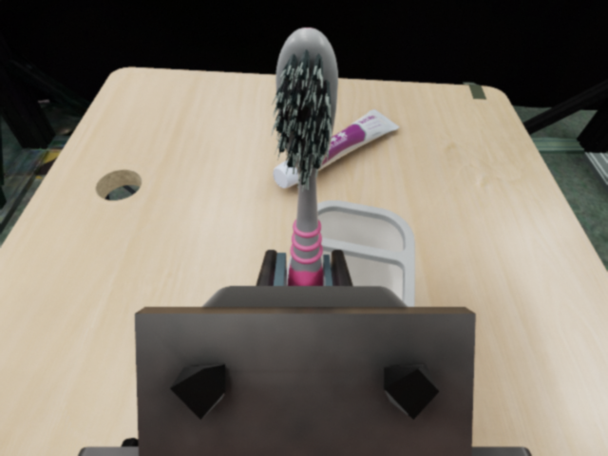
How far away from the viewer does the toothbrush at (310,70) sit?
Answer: 0.08 meters
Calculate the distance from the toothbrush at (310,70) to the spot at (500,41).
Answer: 1.73 meters
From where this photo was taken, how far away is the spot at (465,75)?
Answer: 1.56 meters
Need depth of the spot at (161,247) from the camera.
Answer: 0.38 meters
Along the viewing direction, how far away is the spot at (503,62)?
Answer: 1.52 meters
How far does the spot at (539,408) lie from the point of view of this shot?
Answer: 0.30 meters
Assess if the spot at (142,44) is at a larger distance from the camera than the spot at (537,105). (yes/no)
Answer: No
